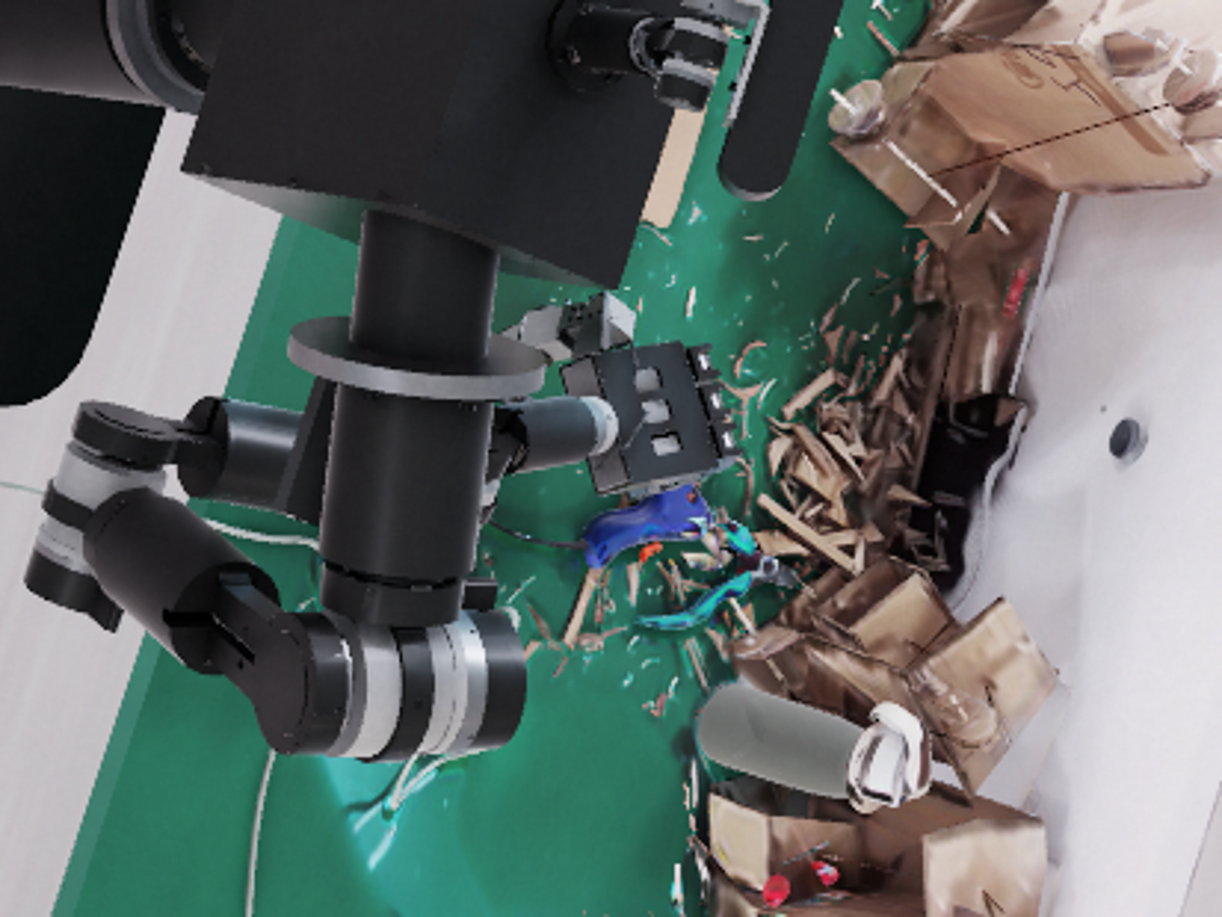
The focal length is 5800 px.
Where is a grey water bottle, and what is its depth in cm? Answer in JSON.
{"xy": [744, 740], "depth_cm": 460.3}
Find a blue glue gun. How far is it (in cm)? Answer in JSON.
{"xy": [619, 525], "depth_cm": 455.1}
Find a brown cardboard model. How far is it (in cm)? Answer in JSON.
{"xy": [1078, 51], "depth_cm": 448.2}
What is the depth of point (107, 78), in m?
4.068
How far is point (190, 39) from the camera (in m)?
3.995
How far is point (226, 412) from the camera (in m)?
4.027
